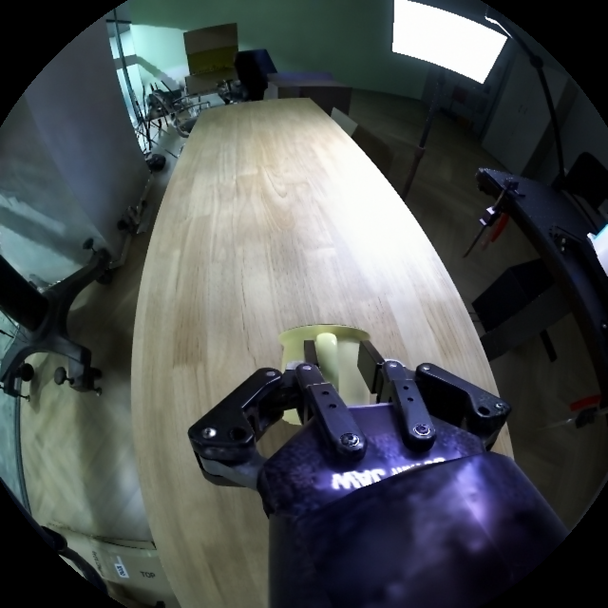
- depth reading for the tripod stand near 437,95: 457 millimetres
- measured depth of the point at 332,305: 326 millimetres
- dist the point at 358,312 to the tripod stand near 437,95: 732 millimetres
